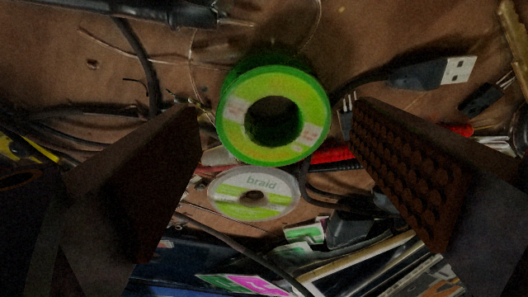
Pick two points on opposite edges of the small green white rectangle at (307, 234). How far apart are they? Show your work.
Actual span ≈ 2.8 cm
Edge pixels: (285, 237), (324, 232)
Apparent span = √((324 - 285)² + (237 - 232)²) = 39 px
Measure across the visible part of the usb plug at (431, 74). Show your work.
Actual span ≈ 1.5 cm
Edge pixels: (430, 55), (433, 89)
Apparent span = √((433 - 430)² + (89 - 55)²) = 34 px
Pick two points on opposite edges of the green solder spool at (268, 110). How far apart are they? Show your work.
Actual span ≈ 4.7 cm
Edge pixels: (218, 136), (321, 84)
Apparent span = √((321 - 218)² + (136 - 84)²) = 115 px
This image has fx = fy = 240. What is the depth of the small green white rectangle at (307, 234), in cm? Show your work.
Depth = focal length · actual span / apparent span = 240 · 2.8 / 39 = 17.2 cm
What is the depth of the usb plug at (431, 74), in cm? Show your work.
Depth = focal length · actual span / apparent span = 240 · 1.5 / 34 = 10.6 cm
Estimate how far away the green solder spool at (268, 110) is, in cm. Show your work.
Depth = focal length · actual span / apparent span = 240 · 4.7 / 115 = 9.8 cm
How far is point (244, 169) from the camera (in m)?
0.129
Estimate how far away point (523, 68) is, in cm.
10.5
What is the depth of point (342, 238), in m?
0.160
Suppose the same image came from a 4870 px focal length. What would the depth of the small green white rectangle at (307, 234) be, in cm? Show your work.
Depth = focal length · actual span / apparent span = 4870 · 2.8 / 39 = 349.6 cm
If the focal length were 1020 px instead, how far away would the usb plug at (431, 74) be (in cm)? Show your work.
Depth = focal length · actual span / apparent span = 1020 · 1.5 / 34 = 45.0 cm
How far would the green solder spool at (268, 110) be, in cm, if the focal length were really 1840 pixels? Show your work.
Depth = focal length · actual span / apparent span = 1840 · 4.7 / 115 = 75.2 cm
